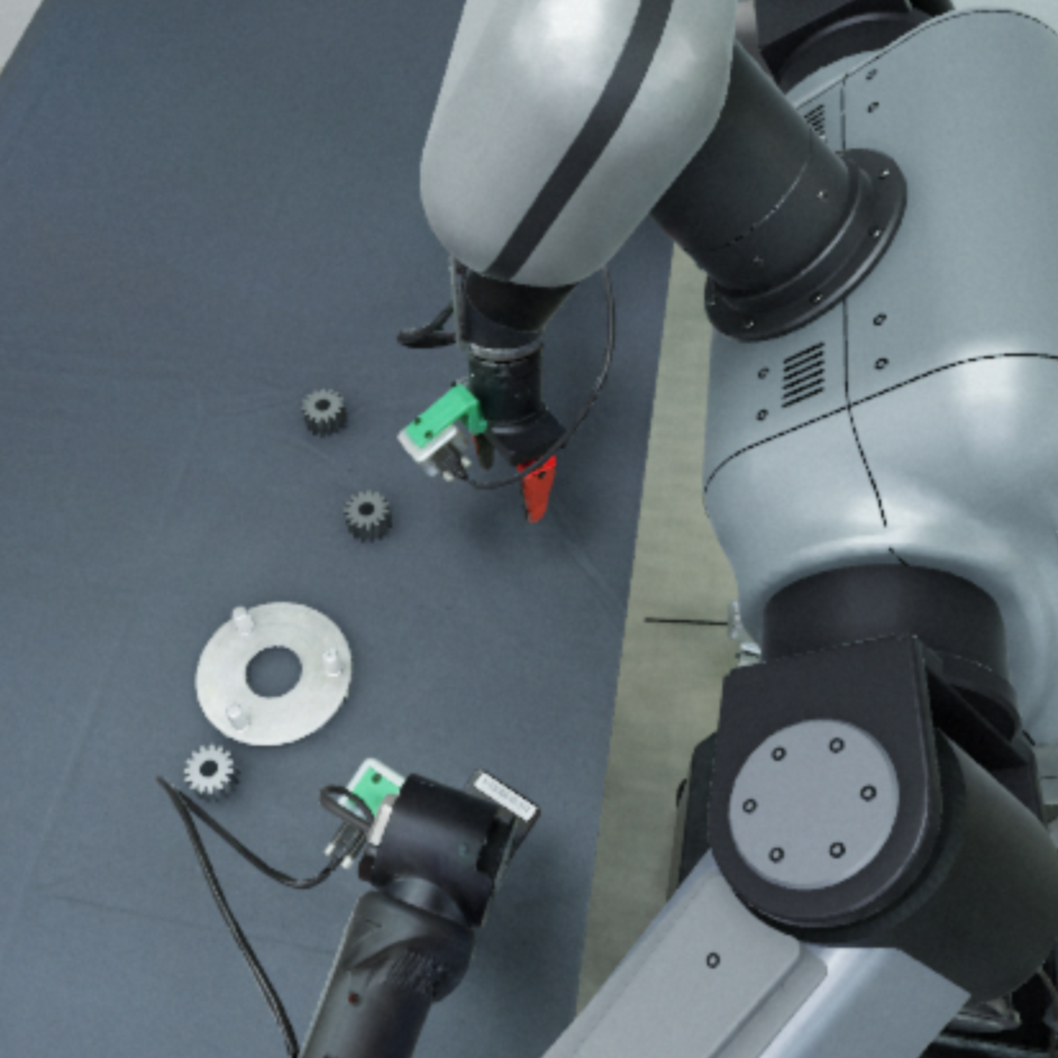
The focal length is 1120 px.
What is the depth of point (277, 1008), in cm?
56.3
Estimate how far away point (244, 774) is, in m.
0.93
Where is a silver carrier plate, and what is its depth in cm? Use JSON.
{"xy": [329, 644], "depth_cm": 97.8}
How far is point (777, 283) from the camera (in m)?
0.46
